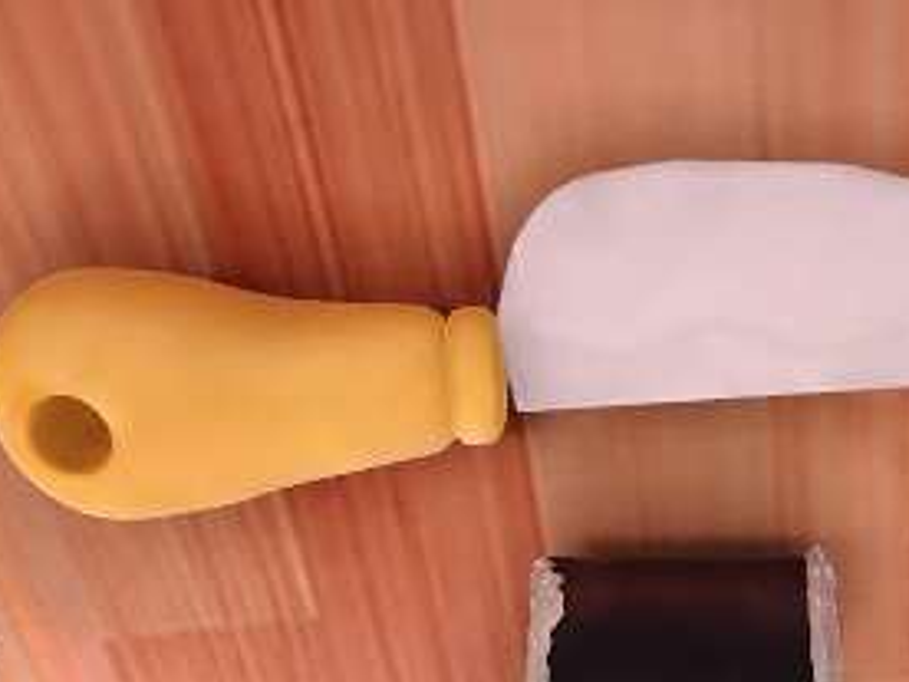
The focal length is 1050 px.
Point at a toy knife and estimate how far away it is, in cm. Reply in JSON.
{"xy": [821, 291], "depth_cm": 11.2}
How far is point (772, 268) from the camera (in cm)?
11.0
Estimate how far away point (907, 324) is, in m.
0.11
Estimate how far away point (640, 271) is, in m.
0.11
